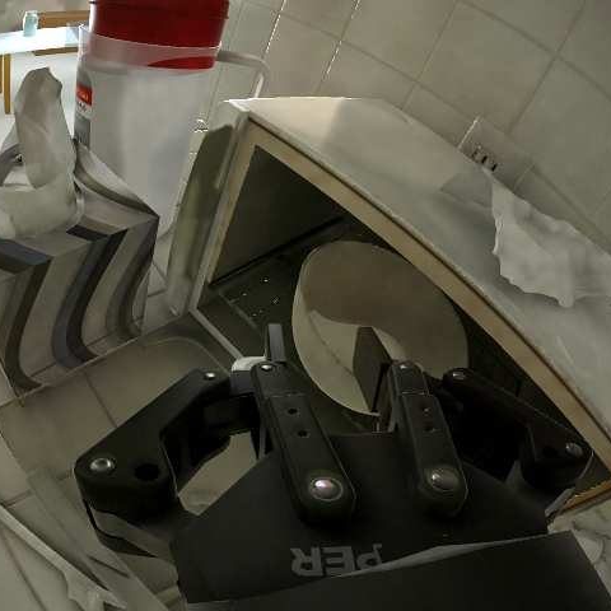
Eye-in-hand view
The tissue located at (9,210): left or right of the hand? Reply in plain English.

To bring the tool in line with the tissue located at (9,210), nudge it left.

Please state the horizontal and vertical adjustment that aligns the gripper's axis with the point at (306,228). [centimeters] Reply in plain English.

The alignment correction needed for the point at (306,228) in the end effector's frame is 1.6 centimeters to the right and 2.3 centimeters up.

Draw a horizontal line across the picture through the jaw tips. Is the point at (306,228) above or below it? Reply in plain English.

In the picture, the point at (306,228) is above the jaw tips.

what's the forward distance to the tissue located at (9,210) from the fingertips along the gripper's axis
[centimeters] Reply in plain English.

The fingertips would draw even with the tissue located at (9,210) after a forward move of 1.0 centimeters.

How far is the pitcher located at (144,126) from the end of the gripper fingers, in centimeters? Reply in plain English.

The separation between the fingertips and the pitcher located at (144,126) measures 22.0 centimeters.

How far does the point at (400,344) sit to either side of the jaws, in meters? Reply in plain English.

To be in line with the point at (400,344), the fingertips should slide 0.080 meters to the right.

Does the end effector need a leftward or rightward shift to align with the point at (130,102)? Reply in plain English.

To line up with the point at (130,102), the gripper must shift left.

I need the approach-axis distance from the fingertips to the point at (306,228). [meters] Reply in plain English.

Depth-wise, along the approach, the point at (306,228) lies in front of the fingers by 0.205 meters.

